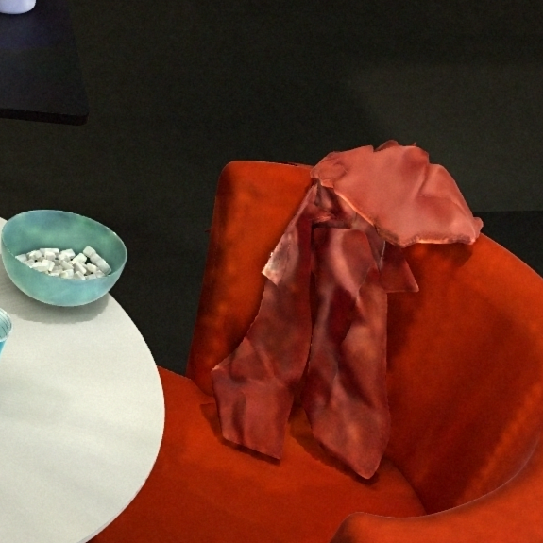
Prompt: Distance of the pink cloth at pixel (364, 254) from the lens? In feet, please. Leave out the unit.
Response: 12.4

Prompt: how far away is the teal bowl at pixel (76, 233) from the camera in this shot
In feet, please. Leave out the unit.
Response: 11.7

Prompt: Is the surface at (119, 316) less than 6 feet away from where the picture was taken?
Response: no

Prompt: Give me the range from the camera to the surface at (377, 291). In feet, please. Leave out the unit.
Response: 12.4

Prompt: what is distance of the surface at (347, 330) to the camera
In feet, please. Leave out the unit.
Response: 12.5

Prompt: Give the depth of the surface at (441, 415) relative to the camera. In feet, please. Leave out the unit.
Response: 12.5

